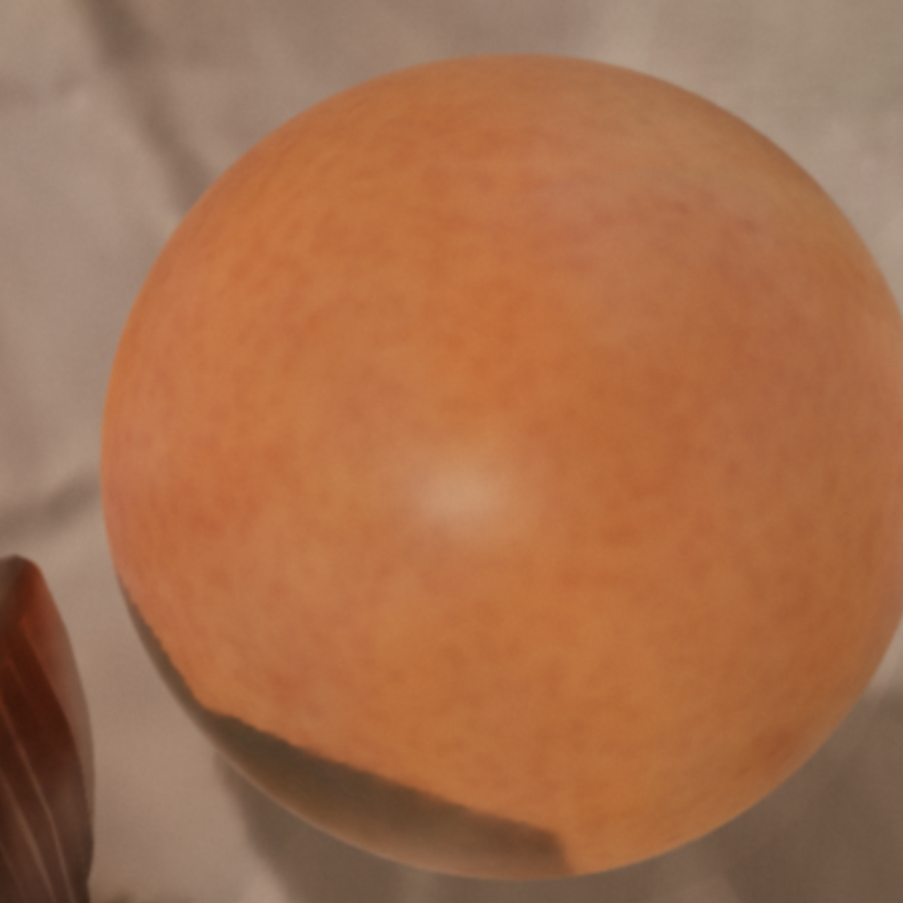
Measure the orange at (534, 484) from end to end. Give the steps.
Physical span ≈ 7.6 cm
Opposite edges: (223, 173), (809, 759)
Span in pixels = sqrt((809 - 223)^2 + (759 - 173)^2) = 829 px
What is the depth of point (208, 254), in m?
0.130
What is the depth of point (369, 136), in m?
0.129
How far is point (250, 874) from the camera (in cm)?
19.4
